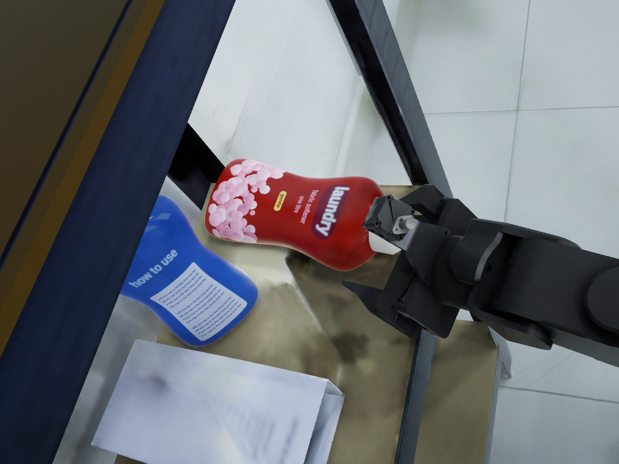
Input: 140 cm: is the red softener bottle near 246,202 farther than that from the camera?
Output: no
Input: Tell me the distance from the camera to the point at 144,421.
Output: About 59.8 cm from the camera.
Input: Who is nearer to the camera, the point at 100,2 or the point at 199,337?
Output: That would be the point at 100,2.
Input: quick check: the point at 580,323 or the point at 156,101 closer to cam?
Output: Pretty sure it's the point at 156,101.
